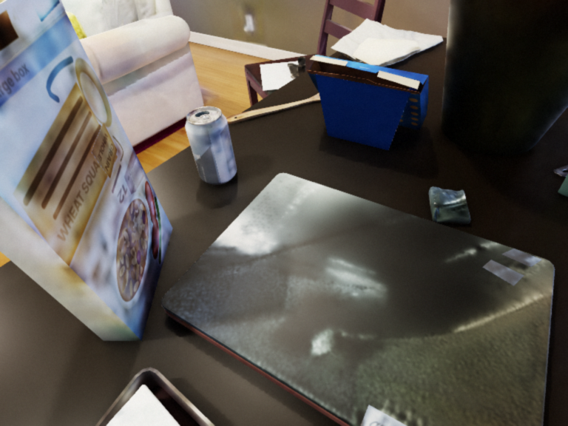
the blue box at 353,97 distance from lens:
57 cm
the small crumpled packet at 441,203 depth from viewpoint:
49 cm
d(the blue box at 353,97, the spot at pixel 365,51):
40 cm
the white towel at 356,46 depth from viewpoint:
94 cm
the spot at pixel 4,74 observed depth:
22 cm
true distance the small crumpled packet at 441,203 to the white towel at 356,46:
64 cm
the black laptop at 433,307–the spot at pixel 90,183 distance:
37 cm
